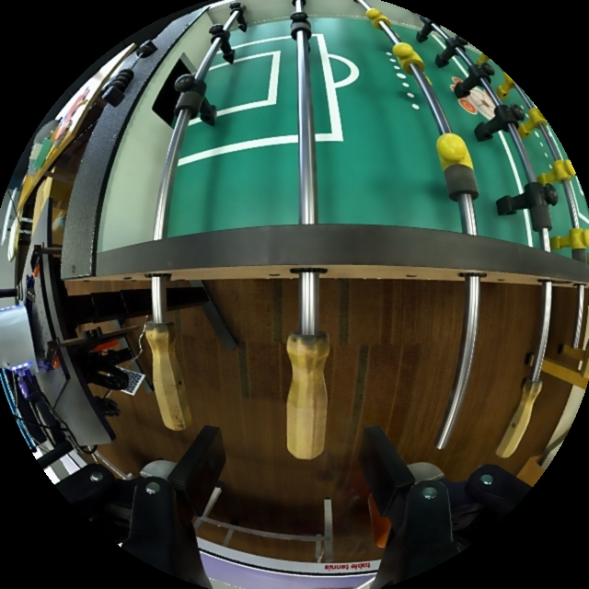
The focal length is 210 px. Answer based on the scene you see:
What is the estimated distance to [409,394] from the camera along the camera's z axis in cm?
92.4

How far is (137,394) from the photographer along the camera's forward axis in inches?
46.41

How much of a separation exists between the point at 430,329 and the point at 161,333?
1.094 m

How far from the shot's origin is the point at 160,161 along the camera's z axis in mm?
244

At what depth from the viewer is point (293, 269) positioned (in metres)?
0.153

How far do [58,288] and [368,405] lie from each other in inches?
51.56

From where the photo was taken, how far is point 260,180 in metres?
0.238

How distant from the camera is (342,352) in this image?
37.92 inches

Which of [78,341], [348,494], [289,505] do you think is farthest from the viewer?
[289,505]

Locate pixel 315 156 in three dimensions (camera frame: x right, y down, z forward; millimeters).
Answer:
(17, -116, 152)

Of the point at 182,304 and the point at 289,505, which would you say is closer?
the point at 182,304

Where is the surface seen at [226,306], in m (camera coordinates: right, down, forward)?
(-0.342, 0.063, 1.031)

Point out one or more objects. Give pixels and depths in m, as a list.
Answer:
- foosball rod (190, 108): 0.164 m

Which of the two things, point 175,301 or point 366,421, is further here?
point 366,421

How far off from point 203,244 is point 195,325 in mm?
1061

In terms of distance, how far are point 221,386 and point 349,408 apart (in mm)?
707

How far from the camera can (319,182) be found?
22.9cm

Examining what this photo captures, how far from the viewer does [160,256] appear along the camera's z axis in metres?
0.143
